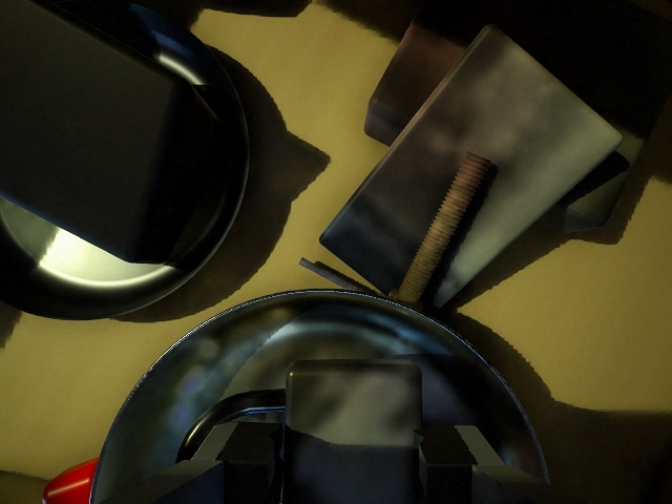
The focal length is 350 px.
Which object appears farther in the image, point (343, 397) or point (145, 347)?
point (145, 347)

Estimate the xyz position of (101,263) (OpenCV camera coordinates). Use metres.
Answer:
(-0.082, 0.004, 0.122)

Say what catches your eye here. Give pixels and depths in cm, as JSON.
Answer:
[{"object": "long bolt", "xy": [405, 291], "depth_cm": 10.6}]

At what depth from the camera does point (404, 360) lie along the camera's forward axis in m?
0.083

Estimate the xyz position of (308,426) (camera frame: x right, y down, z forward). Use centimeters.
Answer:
(-0.6, 3.9, 7.8)

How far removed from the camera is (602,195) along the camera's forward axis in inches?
4.02

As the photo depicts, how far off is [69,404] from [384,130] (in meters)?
0.143

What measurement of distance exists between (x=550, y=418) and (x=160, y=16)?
0.190 meters

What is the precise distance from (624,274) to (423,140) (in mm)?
92

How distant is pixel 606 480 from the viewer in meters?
0.121

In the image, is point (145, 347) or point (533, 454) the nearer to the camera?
point (533, 454)

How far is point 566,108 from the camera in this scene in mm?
88

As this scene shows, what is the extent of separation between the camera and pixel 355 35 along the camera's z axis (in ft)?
0.426

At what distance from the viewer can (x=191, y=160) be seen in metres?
0.102

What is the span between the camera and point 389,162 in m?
0.101

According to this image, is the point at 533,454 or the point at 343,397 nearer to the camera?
the point at 343,397

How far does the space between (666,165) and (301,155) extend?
13.3 centimetres

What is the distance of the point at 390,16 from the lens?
0.130 m
